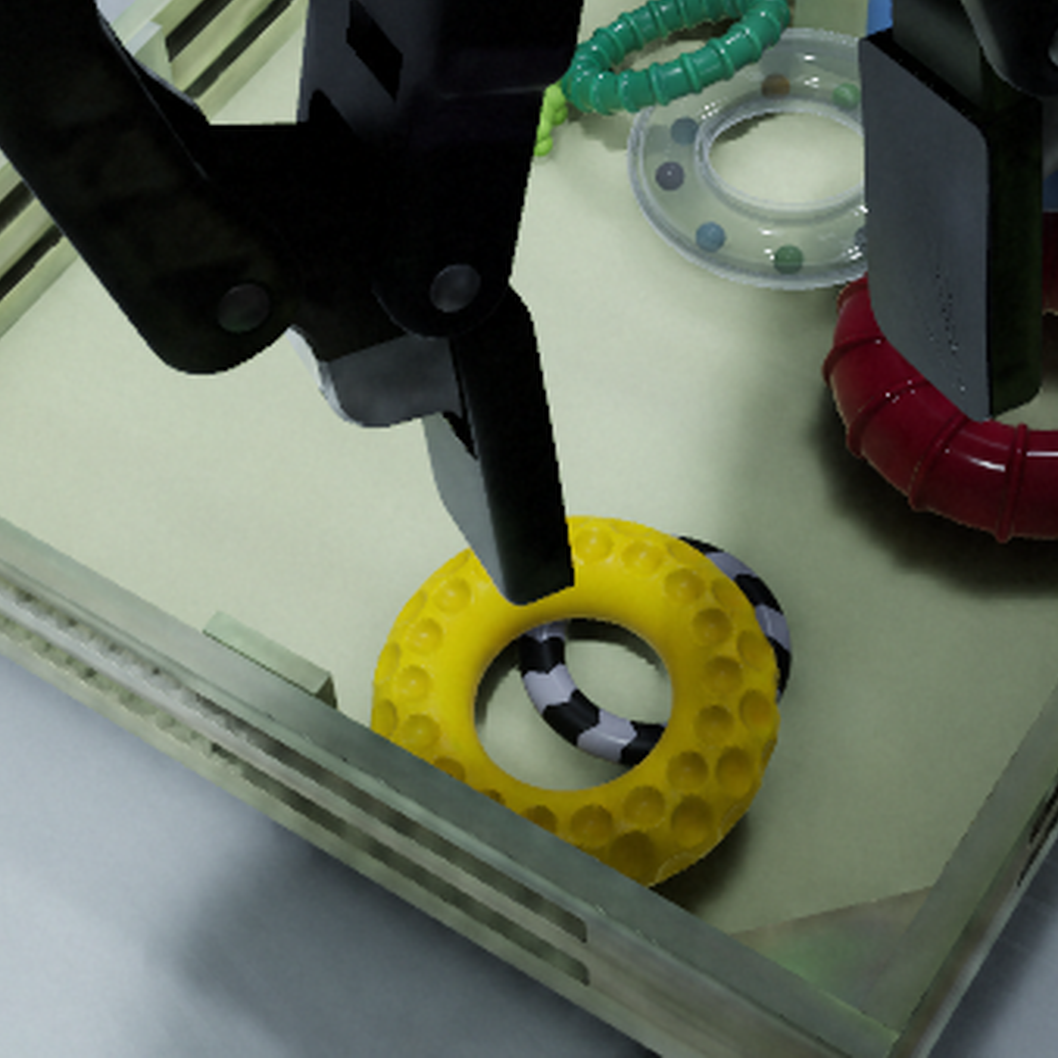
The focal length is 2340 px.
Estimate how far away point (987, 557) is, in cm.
53.9
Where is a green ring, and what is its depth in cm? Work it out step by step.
Pixel: (766, 10)
Endpoints: (562, 92), (786, 2)
Size in the image = √((786 − 562)² + (92 − 2)²) = 241 px
Real size ≈ 6.2 cm
Depth = focal length × real size / size in the image = 2340 × 6.2 / 241 = 60.2 cm
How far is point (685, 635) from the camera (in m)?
0.502
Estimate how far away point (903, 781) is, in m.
0.508
